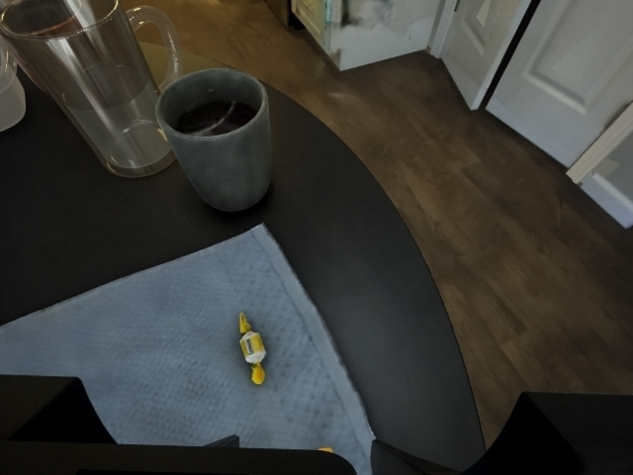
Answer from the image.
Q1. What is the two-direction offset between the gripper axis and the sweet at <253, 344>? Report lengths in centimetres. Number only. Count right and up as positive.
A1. -4, -3

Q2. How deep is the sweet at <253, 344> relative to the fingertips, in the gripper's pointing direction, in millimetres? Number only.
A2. 109

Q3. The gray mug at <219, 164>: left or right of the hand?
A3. left

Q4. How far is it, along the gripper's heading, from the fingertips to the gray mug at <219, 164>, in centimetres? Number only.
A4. 16

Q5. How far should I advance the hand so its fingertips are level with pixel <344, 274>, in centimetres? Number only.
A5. 17

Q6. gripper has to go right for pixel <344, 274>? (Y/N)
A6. Y

